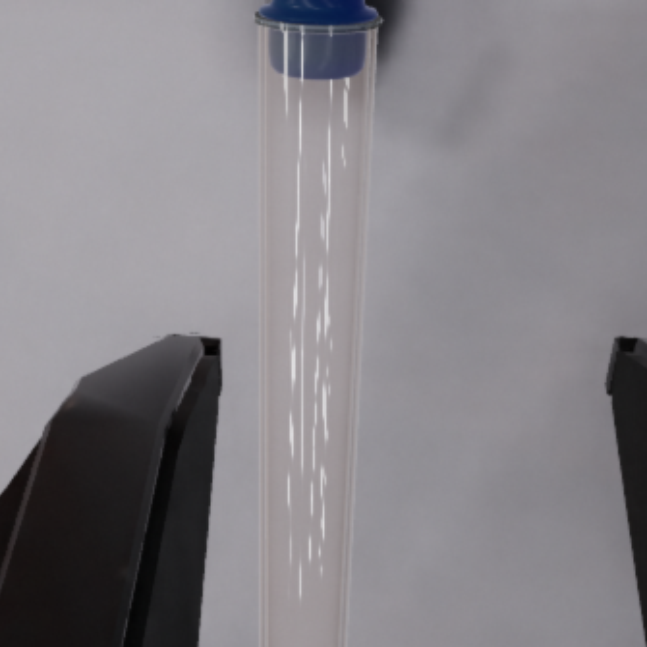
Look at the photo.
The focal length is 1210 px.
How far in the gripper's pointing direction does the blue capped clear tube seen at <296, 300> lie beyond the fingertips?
~2.8 centimetres
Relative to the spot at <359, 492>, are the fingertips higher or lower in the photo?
higher
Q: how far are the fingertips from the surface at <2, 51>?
~7.2 centimetres
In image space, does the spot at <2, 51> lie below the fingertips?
no
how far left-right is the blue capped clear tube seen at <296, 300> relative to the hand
1.3 centimetres left
